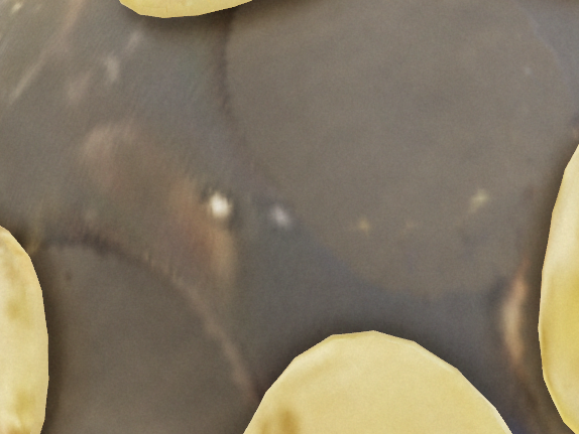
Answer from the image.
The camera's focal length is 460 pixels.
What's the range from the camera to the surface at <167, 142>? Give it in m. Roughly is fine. roughly 0.11 m
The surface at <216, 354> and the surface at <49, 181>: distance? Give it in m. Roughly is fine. roughly 0.07 m
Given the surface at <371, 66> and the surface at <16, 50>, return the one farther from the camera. the surface at <16, 50>
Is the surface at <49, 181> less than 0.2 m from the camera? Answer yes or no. yes
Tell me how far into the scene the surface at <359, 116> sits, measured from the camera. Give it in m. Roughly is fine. roughly 0.10 m
